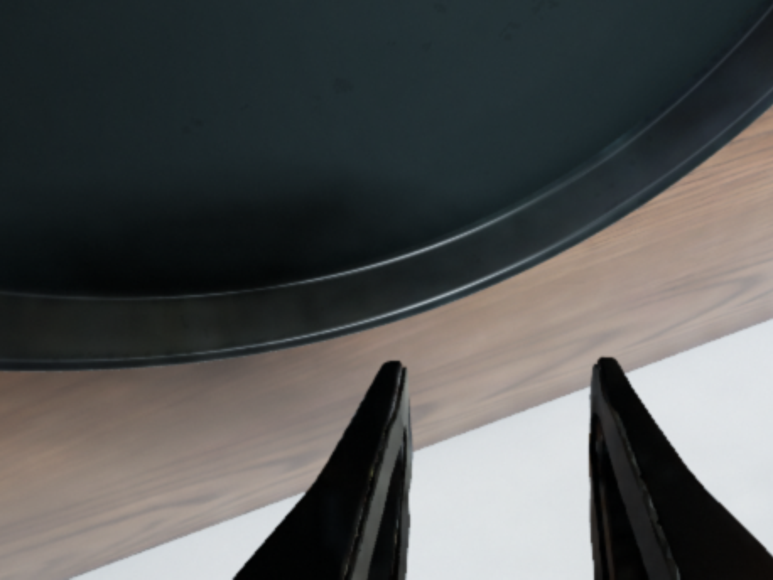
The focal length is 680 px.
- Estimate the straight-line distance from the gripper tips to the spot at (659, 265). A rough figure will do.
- 28 centimetres.
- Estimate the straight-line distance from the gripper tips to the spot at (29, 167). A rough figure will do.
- 14 centimetres.
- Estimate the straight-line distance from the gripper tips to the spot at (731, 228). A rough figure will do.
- 29 centimetres.
